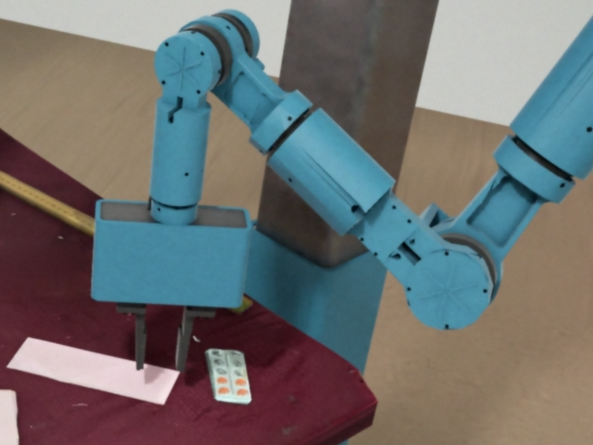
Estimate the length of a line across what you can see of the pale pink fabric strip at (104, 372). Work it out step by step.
Actual size ≈ 16.3 cm
Opposite edges: (17, 352), (171, 388)
Apparent size = √((171 − 17)² + (388 − 352)²) = 158 px
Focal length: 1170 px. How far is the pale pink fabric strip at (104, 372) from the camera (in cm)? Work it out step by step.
Depth = focal length × actual size ÷ apparent size = 1170 × 16.3 ÷ 158 = 120.7 cm
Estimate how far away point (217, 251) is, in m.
1.071
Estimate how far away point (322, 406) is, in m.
1.183
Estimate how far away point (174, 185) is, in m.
1.034
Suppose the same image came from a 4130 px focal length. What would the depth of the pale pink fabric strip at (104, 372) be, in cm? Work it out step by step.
Depth = focal length × actual size ÷ apparent size = 4130 × 16.3 ÷ 158 = 426.1 cm
